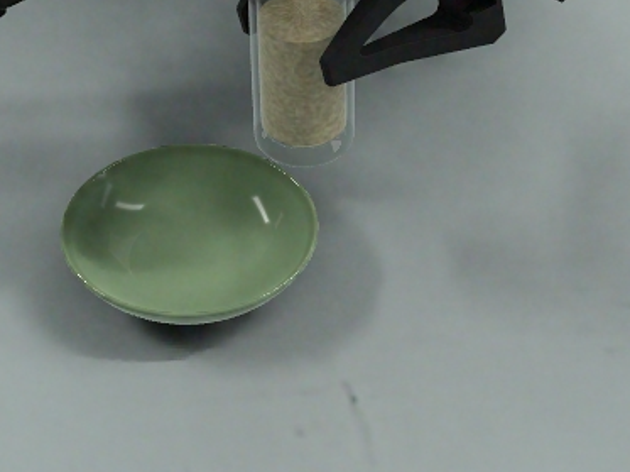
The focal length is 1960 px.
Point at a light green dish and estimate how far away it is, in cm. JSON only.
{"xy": [193, 198], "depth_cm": 79.9}
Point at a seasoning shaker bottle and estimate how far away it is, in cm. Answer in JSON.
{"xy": [325, 122], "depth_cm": 72.8}
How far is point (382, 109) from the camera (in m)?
0.86
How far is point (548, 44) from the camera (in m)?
0.89
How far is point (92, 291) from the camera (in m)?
0.74
